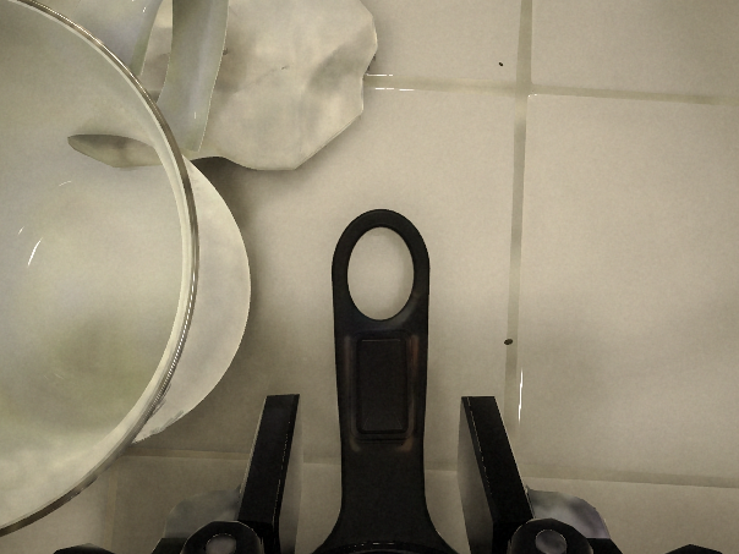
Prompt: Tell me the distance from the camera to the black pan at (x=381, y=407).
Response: Around 17.0 centimeters.

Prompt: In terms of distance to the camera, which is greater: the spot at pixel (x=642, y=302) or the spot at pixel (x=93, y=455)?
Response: The spot at pixel (x=642, y=302), I'd say.

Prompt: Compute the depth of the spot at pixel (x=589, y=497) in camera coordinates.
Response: Somewhere near 21.2 centimeters.

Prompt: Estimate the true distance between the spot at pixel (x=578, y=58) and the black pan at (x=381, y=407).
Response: Somewhere around 12.3 centimeters.

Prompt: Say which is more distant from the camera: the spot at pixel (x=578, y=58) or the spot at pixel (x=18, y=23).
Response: I think the spot at pixel (x=578, y=58).

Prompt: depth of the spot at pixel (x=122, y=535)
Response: That's 21.1 centimeters.

